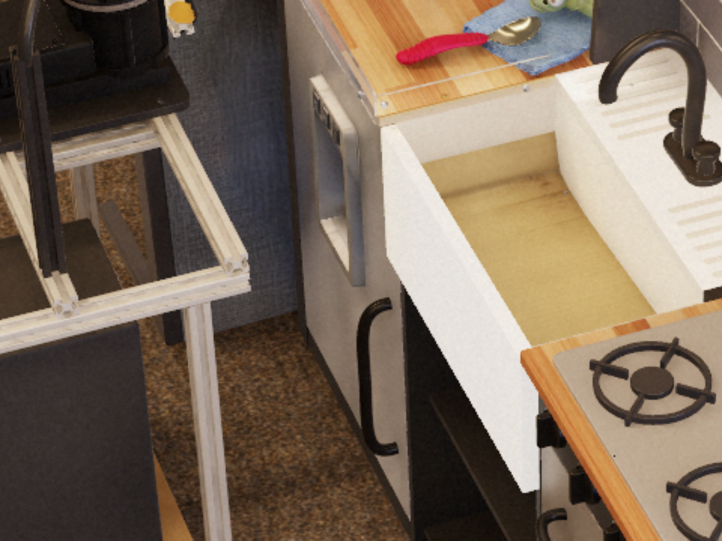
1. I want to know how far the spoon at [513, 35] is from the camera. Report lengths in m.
2.88 m.
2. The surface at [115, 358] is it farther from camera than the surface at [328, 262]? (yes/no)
No.
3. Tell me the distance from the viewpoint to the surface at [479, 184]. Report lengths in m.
2.88 m.
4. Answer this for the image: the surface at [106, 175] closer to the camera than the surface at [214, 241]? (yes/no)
No.
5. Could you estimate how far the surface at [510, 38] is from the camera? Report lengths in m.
2.87 m.
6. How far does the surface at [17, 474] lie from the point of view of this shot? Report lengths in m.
2.80 m.
